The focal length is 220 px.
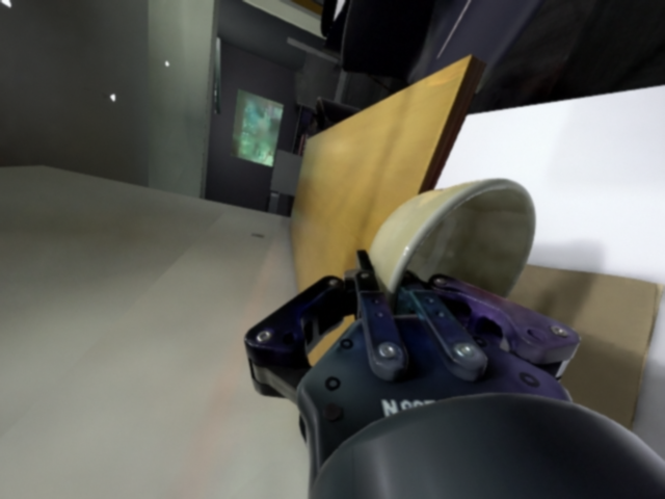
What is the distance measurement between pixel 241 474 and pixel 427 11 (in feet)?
5.185

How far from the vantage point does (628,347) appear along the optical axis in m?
0.148

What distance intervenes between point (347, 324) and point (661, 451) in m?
0.478

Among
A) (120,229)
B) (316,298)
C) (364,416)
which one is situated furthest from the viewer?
(120,229)

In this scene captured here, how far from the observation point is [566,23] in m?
0.867

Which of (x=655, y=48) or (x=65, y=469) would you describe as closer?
(x=65, y=469)

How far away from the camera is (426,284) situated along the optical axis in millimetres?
128

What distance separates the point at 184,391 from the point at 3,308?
2.301 ft

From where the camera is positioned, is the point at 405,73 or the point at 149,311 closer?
the point at 149,311

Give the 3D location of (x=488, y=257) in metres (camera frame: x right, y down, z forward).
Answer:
(0.131, 0.007, 0.187)

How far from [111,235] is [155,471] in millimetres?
1398

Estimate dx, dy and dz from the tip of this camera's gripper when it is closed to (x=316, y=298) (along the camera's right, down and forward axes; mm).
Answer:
(-37, 14, -66)

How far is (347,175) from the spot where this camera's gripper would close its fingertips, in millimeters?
680

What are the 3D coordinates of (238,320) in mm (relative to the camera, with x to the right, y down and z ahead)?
(-410, 310, 972)

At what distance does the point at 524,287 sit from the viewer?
0.210 metres

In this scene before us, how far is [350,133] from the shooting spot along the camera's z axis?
0.846 meters

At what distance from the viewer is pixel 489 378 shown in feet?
0.233

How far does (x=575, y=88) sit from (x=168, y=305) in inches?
69.99

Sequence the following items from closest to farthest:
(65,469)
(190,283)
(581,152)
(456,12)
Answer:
(581,152) < (65,469) < (456,12) < (190,283)

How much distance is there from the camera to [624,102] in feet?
0.563

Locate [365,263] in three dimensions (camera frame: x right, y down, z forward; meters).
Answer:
(0.021, 0.009, 0.146)

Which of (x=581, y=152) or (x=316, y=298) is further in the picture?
(x=581, y=152)

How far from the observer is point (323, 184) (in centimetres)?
114.7

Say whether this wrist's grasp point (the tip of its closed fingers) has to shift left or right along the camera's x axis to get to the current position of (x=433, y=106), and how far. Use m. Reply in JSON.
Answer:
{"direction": "right", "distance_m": 0.150}

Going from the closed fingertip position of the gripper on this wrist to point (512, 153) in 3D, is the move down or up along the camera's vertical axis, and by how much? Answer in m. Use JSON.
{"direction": "up", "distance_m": 0.116}

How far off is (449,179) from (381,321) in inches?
12.58

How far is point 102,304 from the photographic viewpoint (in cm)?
86.2
